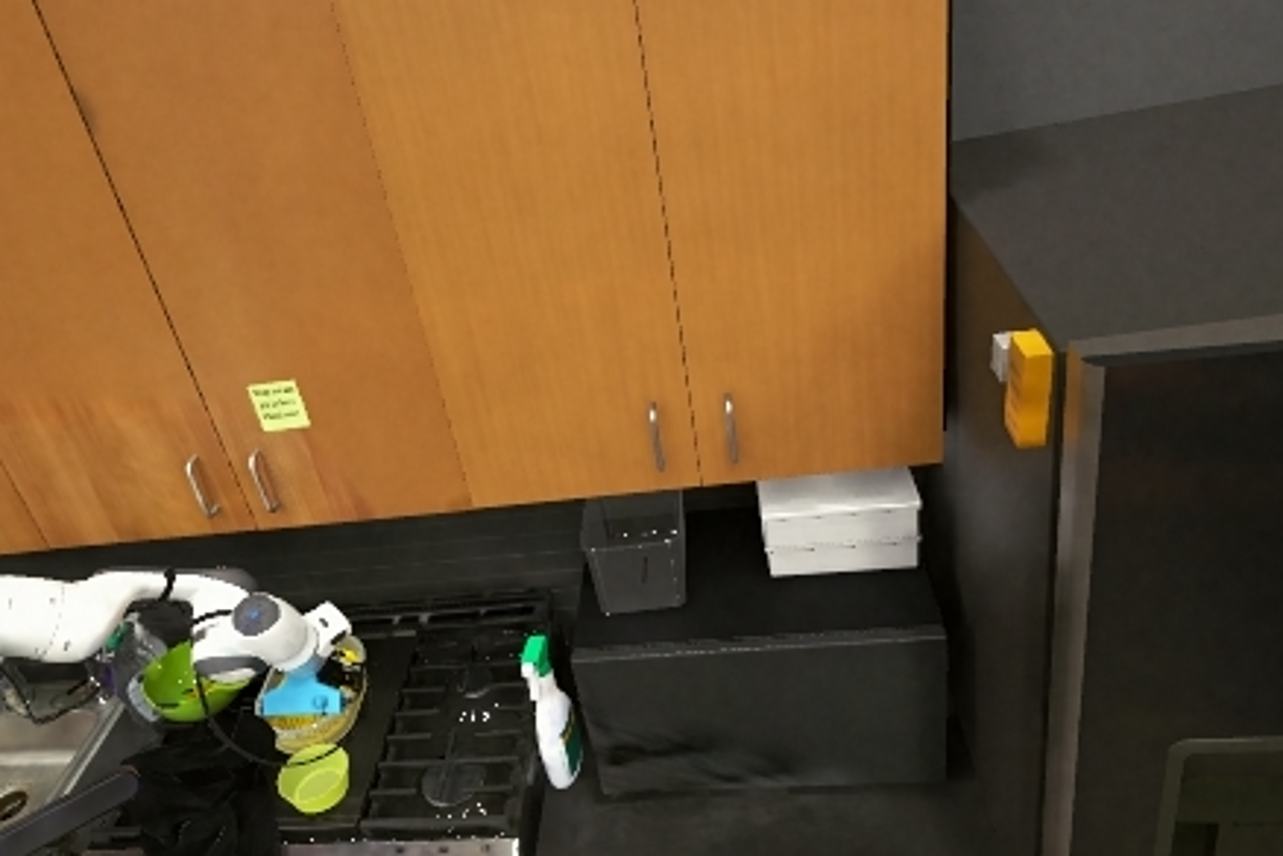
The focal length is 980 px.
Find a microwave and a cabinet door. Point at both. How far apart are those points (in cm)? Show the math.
Microwave: at (824, 719), depth ~ 147.7 cm
Cabinet door: at (546, 397), depth ~ 141.0 cm
Offset across the image ~ 64.0 cm
Depth offset = 147.7 - 141.0 = 6.7 cm
Total distance = sqrt(offset across the image**2 + depth offset**2) = sqrt(64.0**2 + 6.7**2) = 64.3 cm
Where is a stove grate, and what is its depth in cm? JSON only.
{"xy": [388, 766], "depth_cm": 165.4}
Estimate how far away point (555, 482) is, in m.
1.486
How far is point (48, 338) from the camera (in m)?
1.453
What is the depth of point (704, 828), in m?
1.549
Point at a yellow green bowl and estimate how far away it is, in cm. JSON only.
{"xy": [303, 790], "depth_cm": 164.8}
